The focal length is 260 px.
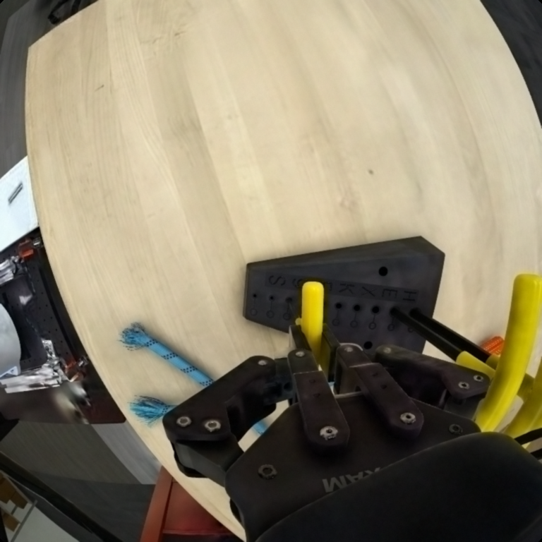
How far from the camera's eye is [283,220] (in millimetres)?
254

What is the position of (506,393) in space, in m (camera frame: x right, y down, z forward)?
(0.126, 0.066, 0.089)

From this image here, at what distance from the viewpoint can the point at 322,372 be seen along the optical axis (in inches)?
3.73

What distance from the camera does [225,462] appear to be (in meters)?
0.06

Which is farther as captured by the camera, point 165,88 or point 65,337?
point 65,337

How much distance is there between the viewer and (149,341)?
255 mm

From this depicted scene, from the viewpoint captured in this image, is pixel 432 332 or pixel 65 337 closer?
pixel 432 332

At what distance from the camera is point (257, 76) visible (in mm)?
223

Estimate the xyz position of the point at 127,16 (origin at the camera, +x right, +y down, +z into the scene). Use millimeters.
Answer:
(-187, -331, 187)

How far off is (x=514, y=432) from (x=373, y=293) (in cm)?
17.4

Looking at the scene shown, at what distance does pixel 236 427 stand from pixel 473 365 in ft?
0.47

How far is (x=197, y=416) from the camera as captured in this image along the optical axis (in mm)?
76

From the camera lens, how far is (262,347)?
278 millimetres

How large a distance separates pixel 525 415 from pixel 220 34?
42.2cm

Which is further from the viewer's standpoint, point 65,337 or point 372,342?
point 65,337

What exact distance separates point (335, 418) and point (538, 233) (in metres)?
0.50

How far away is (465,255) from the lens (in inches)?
10.82
